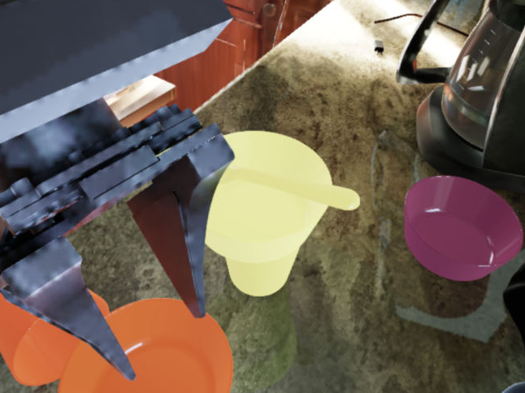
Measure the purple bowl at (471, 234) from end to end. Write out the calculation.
Real span ≈ 12.1 cm
Edge pixels: (404, 228), (522, 228)
Span in the image = 522 − 404 = 118 px
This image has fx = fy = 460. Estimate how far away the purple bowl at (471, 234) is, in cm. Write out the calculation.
Distance = focal length × real span / span in the image = 460 × 12.1 / 118 = 47.2 cm
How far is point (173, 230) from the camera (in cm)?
22.9
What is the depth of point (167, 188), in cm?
21.4
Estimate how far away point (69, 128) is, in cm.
18.3
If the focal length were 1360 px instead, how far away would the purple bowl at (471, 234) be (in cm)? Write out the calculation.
Distance = focal length × real span / span in the image = 1360 × 12.1 / 118 = 139.5 cm
